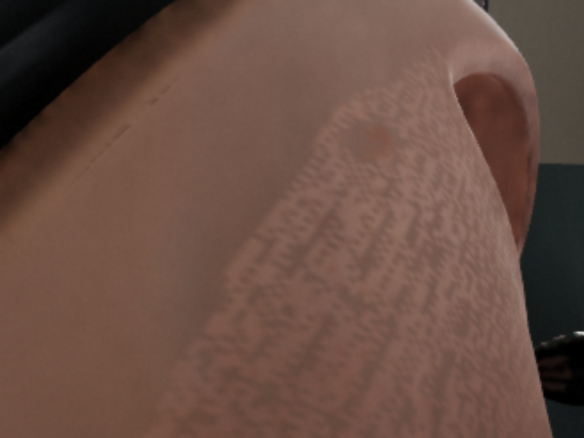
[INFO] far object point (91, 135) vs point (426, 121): Point (426, 121)
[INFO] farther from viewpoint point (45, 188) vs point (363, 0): Point (363, 0)
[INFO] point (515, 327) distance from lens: 17.6 cm
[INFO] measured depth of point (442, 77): 19.1 cm
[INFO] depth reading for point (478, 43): 20.7 cm
